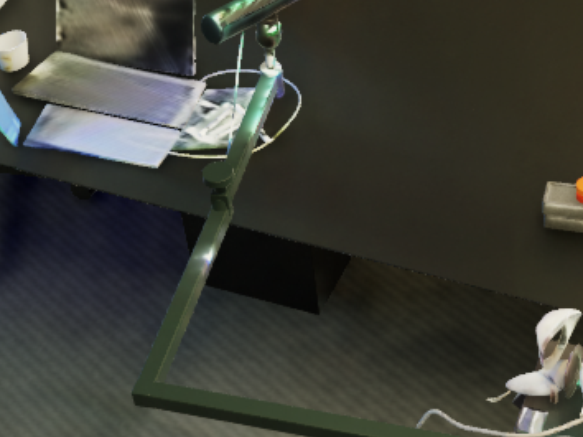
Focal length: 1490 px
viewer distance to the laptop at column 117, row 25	8.7 feet.
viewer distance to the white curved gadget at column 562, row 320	5.9 feet.
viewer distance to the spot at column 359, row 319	10.4 feet.
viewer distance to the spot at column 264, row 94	5.6 feet.
